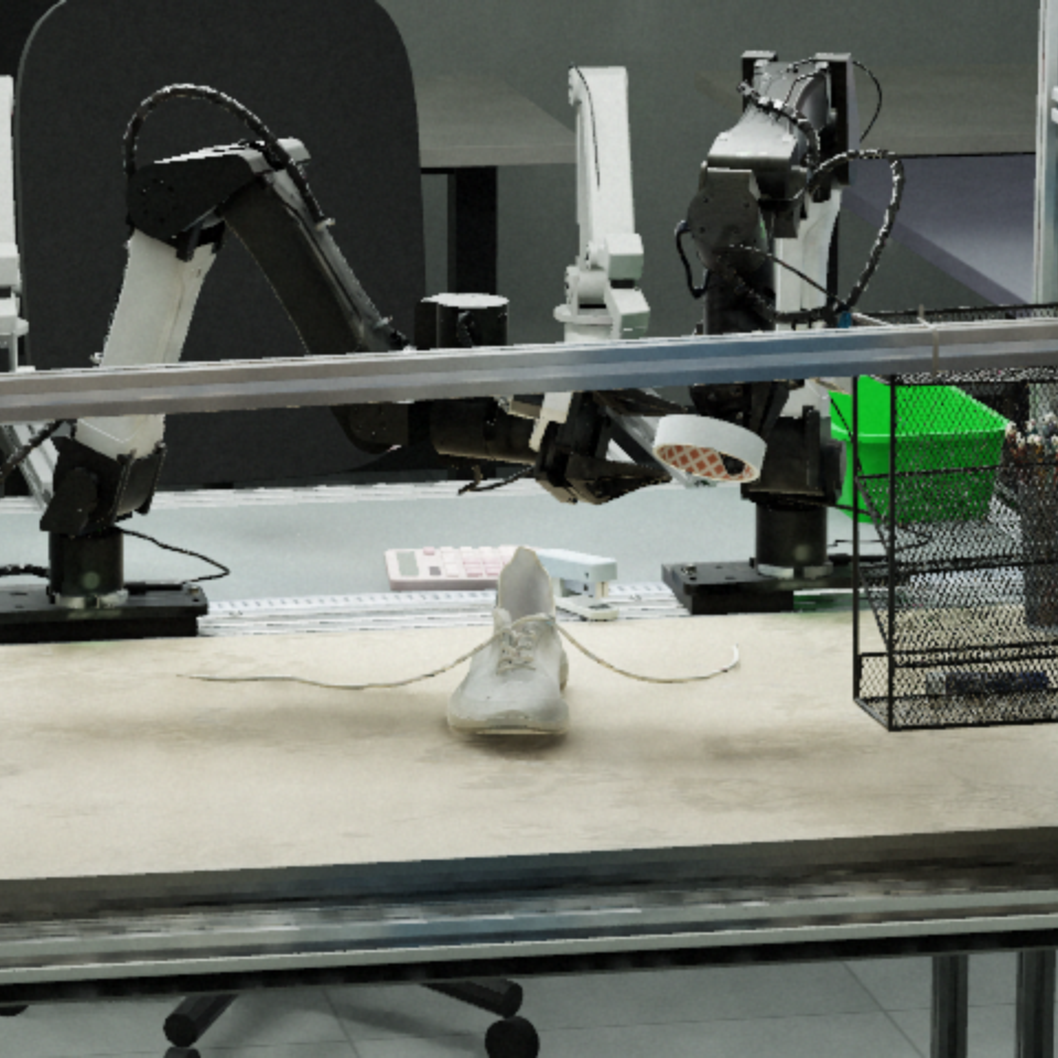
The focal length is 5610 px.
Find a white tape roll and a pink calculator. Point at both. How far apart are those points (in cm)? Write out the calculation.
White tape roll: pixel (691, 433), depth ≈ 437.6 cm
Pink calculator: pixel (430, 565), depth ≈ 491.9 cm
Offset in the image plane ≈ 24.2 cm
Depth offset = 491.9 − 437.6 = 54.3 cm
Straight-line distance = √(offset in the image plane² + depth offset²) = √(24.2² + 54.3²) = 59.4 cm
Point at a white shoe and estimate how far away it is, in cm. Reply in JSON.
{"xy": [501, 697], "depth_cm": 435.6}
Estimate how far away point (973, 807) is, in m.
4.180
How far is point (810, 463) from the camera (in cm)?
476.1
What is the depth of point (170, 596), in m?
4.733
